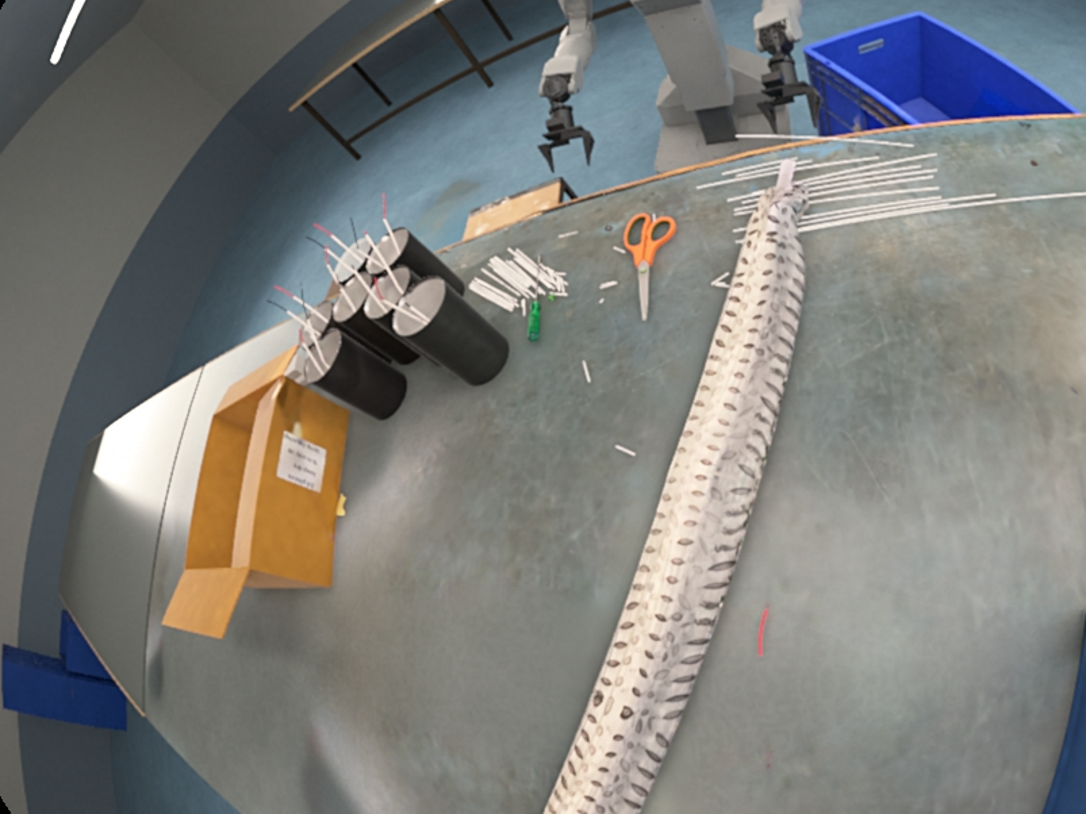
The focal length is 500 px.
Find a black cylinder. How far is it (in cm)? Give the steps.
Position in the image: (465, 344)
Edges: (417, 348), (462, 297)
Size in the image = √((462 − 417)² + (348 − 297)²) = 68 px
True size ≈ 9.2 cm
Depth = focal length × true size ÷ size in the image = 500 × 9.2 ÷ 68 = 67.6 cm
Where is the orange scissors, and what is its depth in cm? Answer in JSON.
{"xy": [643, 261], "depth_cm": 71.0}
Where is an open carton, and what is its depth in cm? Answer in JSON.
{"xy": [287, 463], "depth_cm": 69.6}
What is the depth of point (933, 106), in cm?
122.2
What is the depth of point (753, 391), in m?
0.549
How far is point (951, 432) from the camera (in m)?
0.459
